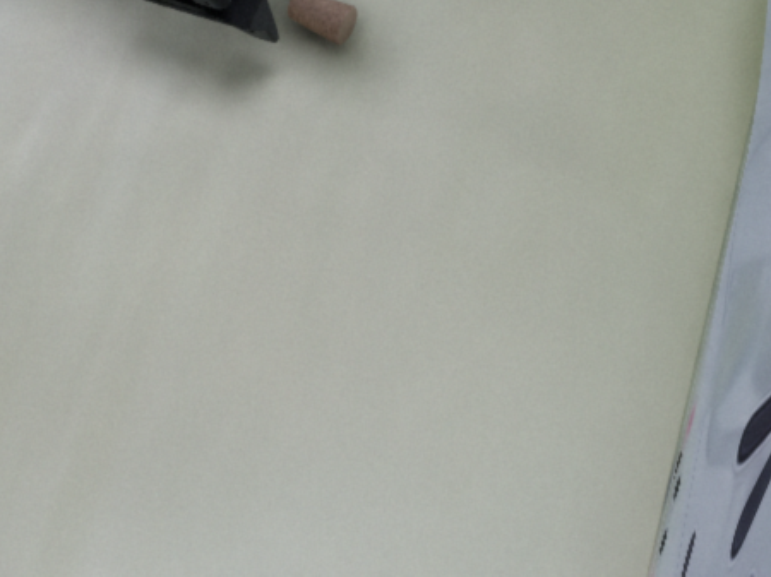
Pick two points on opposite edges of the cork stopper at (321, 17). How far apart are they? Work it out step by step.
Actual size: about 3.8 cm
Opposite edges: (287, 7), (354, 27)
Size in the image = sqrt((354 - 287)^2 + (27 - 7)^2) = 70 px
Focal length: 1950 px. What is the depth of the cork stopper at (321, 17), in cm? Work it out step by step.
Depth = focal length * actual size / size in the image = 1950 * 3.8 / 70 = 105.9 cm
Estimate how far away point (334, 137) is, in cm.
103.4
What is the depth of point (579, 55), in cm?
105.4
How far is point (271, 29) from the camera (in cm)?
98.0
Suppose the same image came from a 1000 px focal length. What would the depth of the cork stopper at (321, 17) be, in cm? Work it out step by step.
Depth = focal length * actual size / size in the image = 1000 * 3.8 / 70 = 54.3 cm
